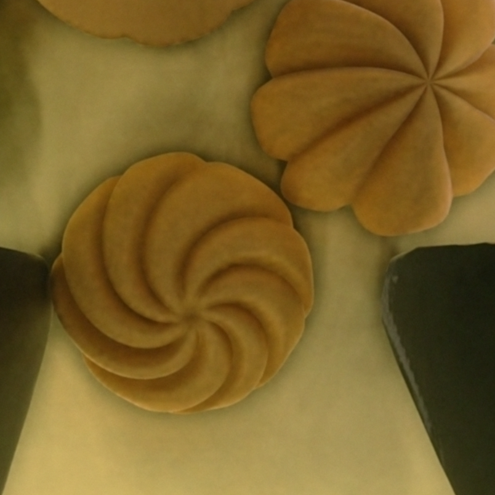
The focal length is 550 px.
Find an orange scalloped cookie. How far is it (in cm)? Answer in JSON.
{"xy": [212, 322], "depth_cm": 7.6}
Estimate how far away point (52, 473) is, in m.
0.10
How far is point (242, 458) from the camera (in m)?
0.10
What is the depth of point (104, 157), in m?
0.09
